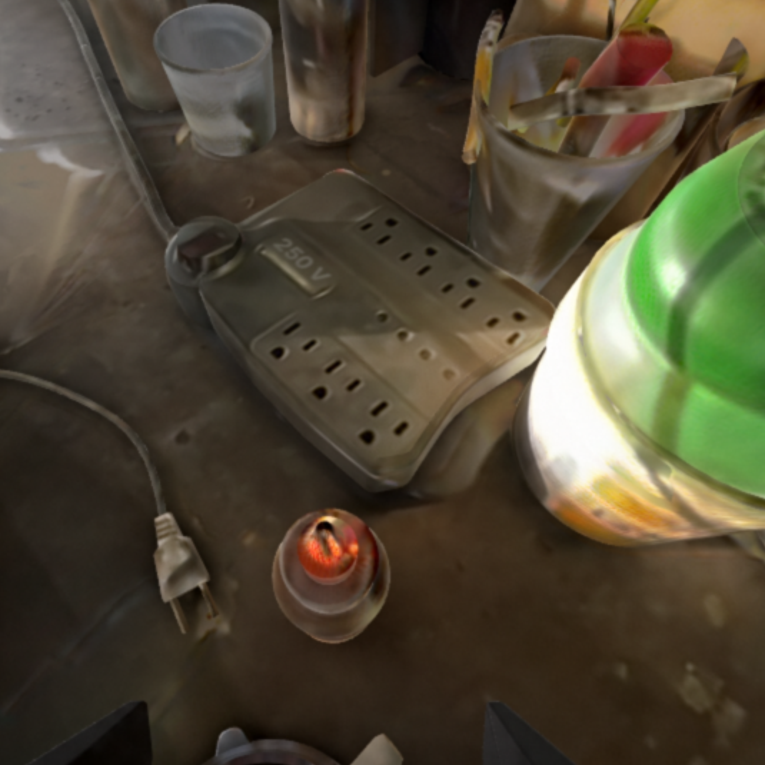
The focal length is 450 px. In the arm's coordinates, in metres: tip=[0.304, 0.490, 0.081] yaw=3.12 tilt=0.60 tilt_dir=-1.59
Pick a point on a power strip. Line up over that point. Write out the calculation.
Power strip: at (358, 315)
Spot straight below the gripper: (337, 675)
Offset right in the picture: about 0.007 m
Offset up in the picture: about 0.148 m
Picture right, in the arm's axes = (cos(yaw), sin(yaw)) = (cos(3.12), sin(3.12)) = (-1.000, 0.022)
Picture up, in the arm's axes = (-sin(yaw), cos(yaw)) = (-0.022, -1.000)
Move = offset right * picture right + offset up * picture up = 0.007 * (-1.000, 0.022) + 0.148 * (-0.022, -1.000) = (-0.010, -0.148) m
New position = tip + move = (0.304, 0.490) + (-0.010, -0.148) = (0.294, 0.342) m
Distance to move = sqrt((-0.010)^2 + (-0.148)^2) = 0.148 m
Lined up already (within 0.02 m)? 0.148 >= 0.02, so no
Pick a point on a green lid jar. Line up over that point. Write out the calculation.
Green lid jar: at (701, 516)
Spot straight below the gripper: (337, 675)
Offset right in the picture: about 0.110 m
Offset up in the picture: about 0.048 m
Picture right, in the arm's axes = (cos(yaw), sin(yaw)) = (cos(3.12), sin(3.12)) = (-1.000, 0.022)
Picture up, in the arm's axes = (-sin(yaw), cos(yaw)) = (-0.022, -1.000)
Move = offset right * picture right + offset up * picture up = 0.110 * (-1.000, 0.022) + 0.048 * (-0.022, -1.000) = (-0.111, -0.046) m
New position = tip + move = (0.304, 0.490) + (-0.111, -0.046) = (0.193, 0.444) m
Distance to move = sqrt((-0.111)^2 + (-0.046)^2) = 0.120 m
Lined up already (within 0.02 m)? 0.120 >= 0.02, so no
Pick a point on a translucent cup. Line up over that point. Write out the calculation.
Translucent cup: at (233, 119)
Spot straight below the gripper: (337, 675)
Offset right in the picture: about -0.068 m
Offset up in the picture: about 0.299 m
Picture right, in the arm's axes = (cos(yaw), sin(yaw)) = (cos(3.12), sin(3.12)) = (-1.000, 0.022)
Picture up, in the arm's axes = (-sin(yaw), cos(yaw)) = (-0.022, -1.000)
Move = offset right * picture right + offset up * picture up = -0.068 * (-1.000, 0.022) + 0.299 * (-0.022, -1.000) = (0.061, -0.300) m
New position = tip + move = (0.304, 0.490) + (0.061, -0.300) = (0.365, 0.190) m
Distance to move = sqrt(0.061^2 + (-0.300)^2) = 0.306 m
Lined up already (within 0.02 m)? 0.306 >= 0.02, so no
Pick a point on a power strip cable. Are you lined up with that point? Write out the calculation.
Power strip cable: at (159, 206)
Spot straight below the gripper: (337, 675)
Offset right in the picture: about -0.111 m
Offset up in the picture: about 0.247 m
Picture right, in the arm's axes = (cos(yaw), sin(yaw)) = (cos(3.12), sin(3.12)) = (-1.000, 0.022)
Picture up, in the arm's axes = (-sin(yaw), cos(yaw)) = (-0.022, -1.000)
Move = offset right * picture right + offset up * picture up = -0.111 * (-1.000, 0.022) + 0.247 * (-0.022, -1.000) = (0.106, -0.249) m
New position = tip + move = (0.304, 0.490) + (0.106, -0.249) = (0.410, 0.241) m
Distance to move = sqrt(0.106^2 + (-0.249)^2) = 0.271 m
Lined up (within 0.02 m)? 0.271 >= 0.02, so no
